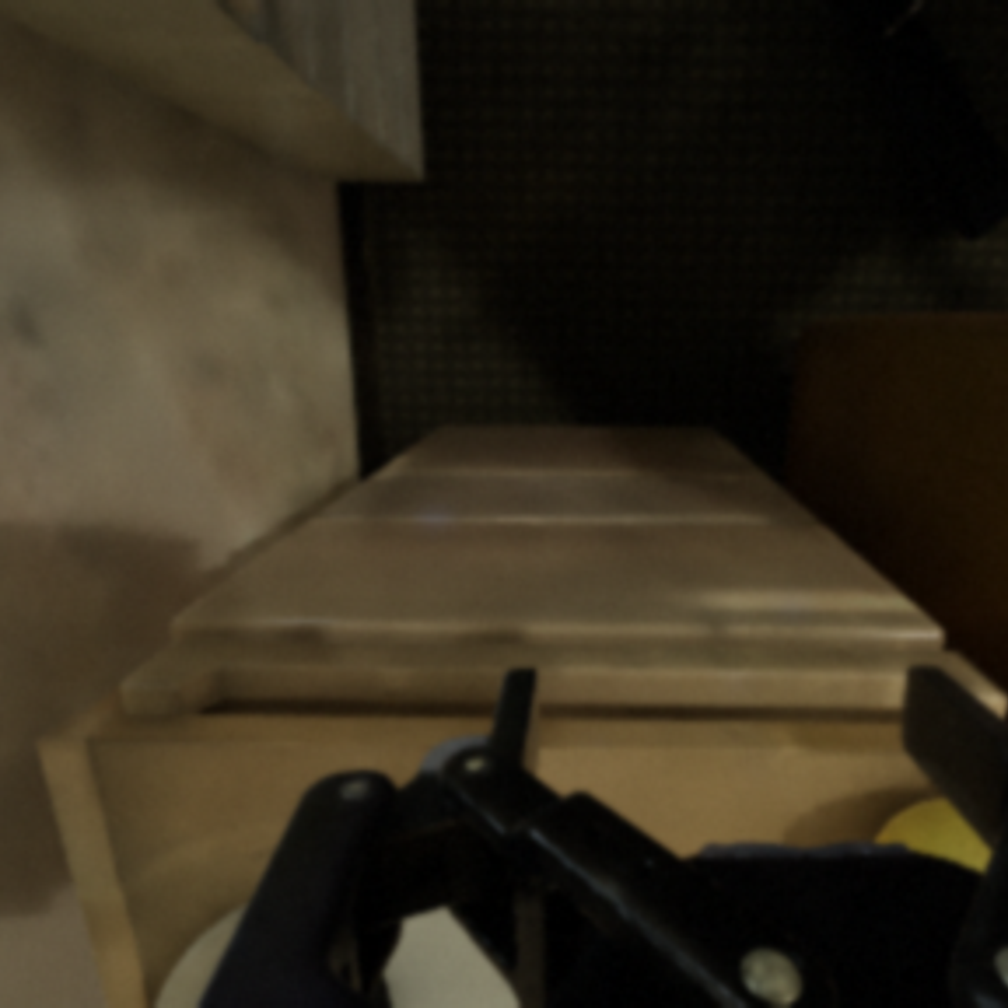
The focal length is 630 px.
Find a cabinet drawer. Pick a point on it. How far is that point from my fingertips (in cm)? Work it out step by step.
Where the fingertips would meet: pixel (712, 678), depth ≈ 16.5 cm
Cabinet drawer: pixel (687, 607), depth ≈ 33.0 cm
Ahead = object depth − fingertip depth = 33.0 − 16.5 = 16.5 cm
Right of the fingertips ≈ 2.0 cm
Down from the fingertips ≈ 0.9 cm
Distance = √(ahead² + right² + down²) = √(16.5² + 2.0² + 0.9²) = 16.6 cm
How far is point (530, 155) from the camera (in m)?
0.856
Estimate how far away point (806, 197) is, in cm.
87.0
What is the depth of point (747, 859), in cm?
8.6
